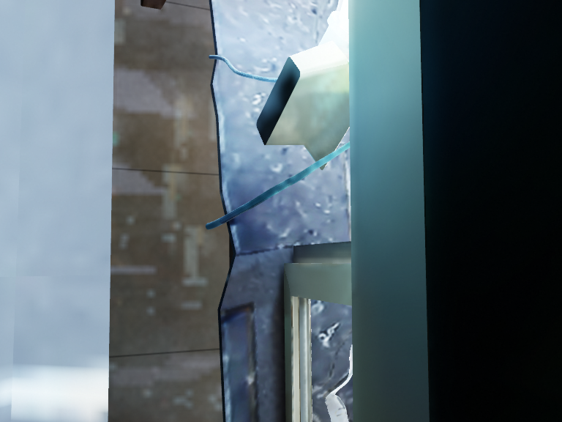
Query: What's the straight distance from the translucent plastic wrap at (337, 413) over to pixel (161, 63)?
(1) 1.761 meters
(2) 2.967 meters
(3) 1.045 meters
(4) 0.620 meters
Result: 3
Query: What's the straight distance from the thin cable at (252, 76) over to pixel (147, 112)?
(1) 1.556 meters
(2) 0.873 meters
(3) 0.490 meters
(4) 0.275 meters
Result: 2
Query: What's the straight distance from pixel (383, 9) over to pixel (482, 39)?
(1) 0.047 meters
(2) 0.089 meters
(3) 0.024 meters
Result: 2
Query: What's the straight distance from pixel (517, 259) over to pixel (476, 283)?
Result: 0.028 meters
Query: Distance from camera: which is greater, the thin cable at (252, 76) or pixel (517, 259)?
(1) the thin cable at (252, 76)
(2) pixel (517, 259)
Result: 1
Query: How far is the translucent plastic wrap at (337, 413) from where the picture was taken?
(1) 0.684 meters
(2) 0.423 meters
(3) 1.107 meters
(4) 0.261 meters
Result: 1
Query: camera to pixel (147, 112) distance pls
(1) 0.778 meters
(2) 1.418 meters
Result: 2
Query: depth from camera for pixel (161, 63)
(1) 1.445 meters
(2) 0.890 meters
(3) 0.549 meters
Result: 1
